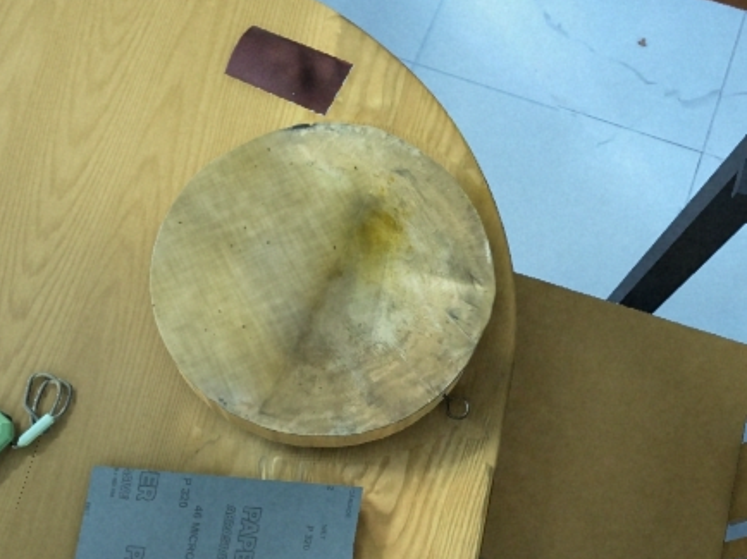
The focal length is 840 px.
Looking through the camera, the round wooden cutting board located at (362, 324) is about 73 cm away.
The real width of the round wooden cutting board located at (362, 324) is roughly 30 cm.
